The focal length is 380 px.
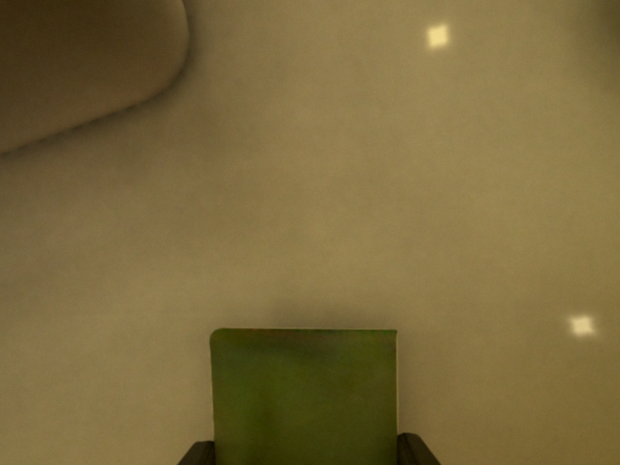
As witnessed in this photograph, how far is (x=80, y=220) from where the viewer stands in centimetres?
12.0

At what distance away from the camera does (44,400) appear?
0.126 m

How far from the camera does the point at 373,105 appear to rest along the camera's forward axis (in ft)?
0.379

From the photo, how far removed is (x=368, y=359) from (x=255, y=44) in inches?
3.77

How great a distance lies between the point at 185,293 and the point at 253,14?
8.9 centimetres

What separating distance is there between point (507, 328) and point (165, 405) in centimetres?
11.6

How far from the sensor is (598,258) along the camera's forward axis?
120 millimetres

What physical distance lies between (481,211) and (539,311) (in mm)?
38

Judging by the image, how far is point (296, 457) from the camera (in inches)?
3.60

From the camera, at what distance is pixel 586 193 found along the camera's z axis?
118 millimetres

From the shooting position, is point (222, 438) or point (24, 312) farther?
point (24, 312)

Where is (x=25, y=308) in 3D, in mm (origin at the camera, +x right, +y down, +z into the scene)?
(-94, 25, 123)

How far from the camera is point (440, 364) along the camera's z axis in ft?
0.407

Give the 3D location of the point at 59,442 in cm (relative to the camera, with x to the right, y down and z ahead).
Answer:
(-8.6, 7.2, 12.8)

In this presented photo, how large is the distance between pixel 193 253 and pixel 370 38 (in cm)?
8.6

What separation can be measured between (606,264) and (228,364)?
0.394 feet

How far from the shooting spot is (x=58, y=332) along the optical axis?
0.406 ft

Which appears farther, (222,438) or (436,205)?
(436,205)

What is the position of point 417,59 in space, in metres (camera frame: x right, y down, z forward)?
(0.033, -0.053, 0.114)

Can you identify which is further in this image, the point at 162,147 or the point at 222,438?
the point at 162,147

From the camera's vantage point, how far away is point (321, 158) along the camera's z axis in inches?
4.62
